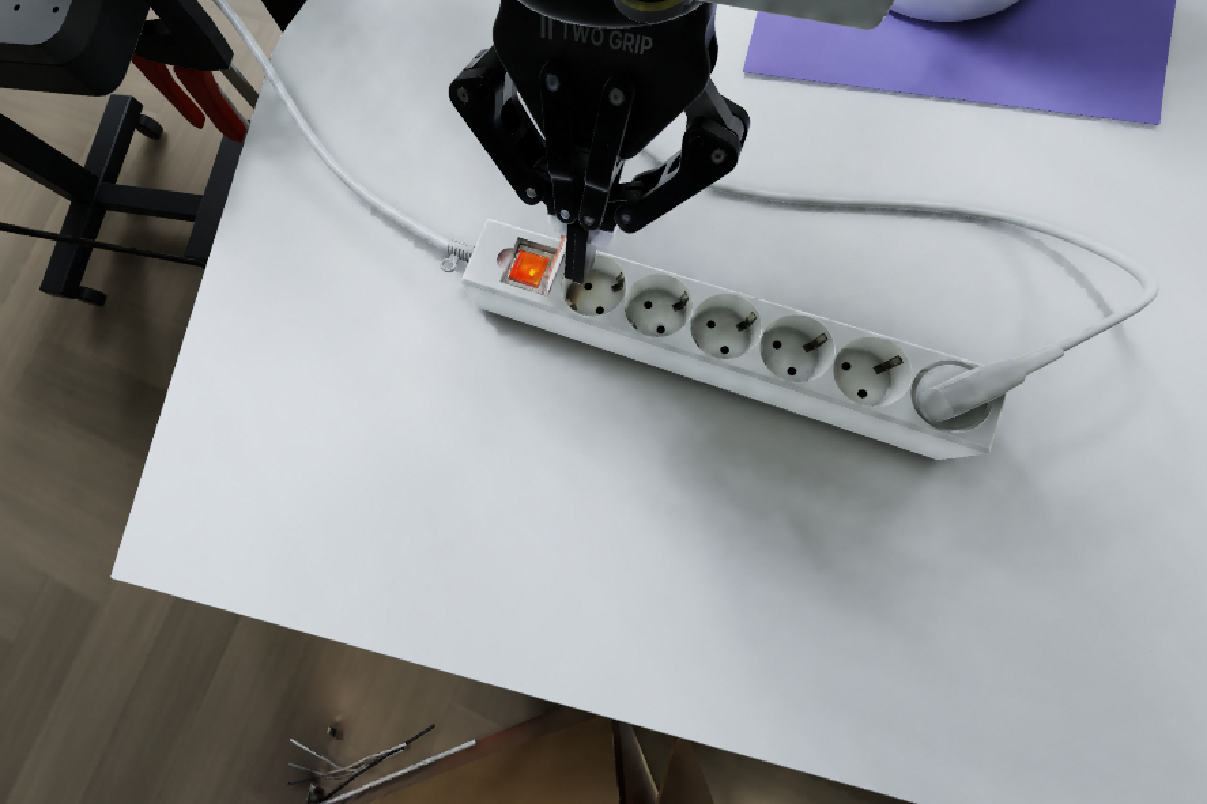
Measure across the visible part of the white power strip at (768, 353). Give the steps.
Real span ≈ 34.8 cm
Opposite edges: (447, 254), (998, 424)
Apparent span = √((998 - 447)² + (424 - 254)²) = 577 px
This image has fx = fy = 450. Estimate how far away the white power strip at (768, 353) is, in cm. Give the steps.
Depth = focal length · real span / apparent span = 450 · 34.8 / 577 = 27.1 cm
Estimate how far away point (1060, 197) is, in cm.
29.4
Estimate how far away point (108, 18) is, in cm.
30.4
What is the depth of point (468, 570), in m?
0.31
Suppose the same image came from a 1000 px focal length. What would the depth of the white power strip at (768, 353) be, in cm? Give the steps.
Depth = focal length · real span / apparent span = 1000 · 34.8 / 577 = 60.3 cm
